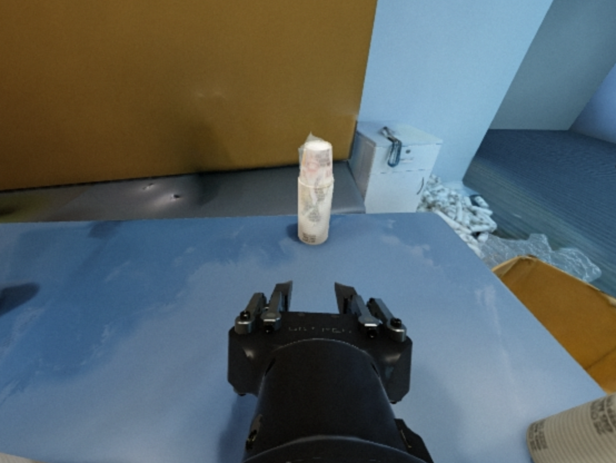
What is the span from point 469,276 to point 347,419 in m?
0.394

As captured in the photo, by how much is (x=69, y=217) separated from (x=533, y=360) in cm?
140.4

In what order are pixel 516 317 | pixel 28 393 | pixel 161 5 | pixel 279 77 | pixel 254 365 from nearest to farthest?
pixel 254 365, pixel 28 393, pixel 516 317, pixel 161 5, pixel 279 77

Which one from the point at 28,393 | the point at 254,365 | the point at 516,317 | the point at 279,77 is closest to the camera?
the point at 254,365

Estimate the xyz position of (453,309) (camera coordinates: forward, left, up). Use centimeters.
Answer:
(31.7, -20.0, -10.5)

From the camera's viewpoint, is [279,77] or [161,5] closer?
[161,5]

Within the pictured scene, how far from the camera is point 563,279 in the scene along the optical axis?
1.036 m

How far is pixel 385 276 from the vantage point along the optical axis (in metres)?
0.356

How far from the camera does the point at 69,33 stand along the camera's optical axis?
29.66 inches

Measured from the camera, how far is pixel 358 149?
5.243 feet

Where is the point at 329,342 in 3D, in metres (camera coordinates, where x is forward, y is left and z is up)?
(0.088, -0.008, -0.042)

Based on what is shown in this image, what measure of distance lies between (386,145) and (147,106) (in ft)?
4.206

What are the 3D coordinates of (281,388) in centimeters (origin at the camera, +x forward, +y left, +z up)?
(7.0, 0.8, -4.7)

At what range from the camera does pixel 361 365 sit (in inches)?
3.21

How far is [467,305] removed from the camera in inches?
12.71

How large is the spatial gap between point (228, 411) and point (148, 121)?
4.013ft

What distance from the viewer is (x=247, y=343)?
107mm

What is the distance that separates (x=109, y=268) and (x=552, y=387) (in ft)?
1.928

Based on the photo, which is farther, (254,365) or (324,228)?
(324,228)

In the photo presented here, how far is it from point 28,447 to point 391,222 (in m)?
0.536

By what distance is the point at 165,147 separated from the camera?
3.529ft

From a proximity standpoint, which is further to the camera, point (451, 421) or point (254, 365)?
point (451, 421)

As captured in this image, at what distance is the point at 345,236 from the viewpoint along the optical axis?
1.394 feet
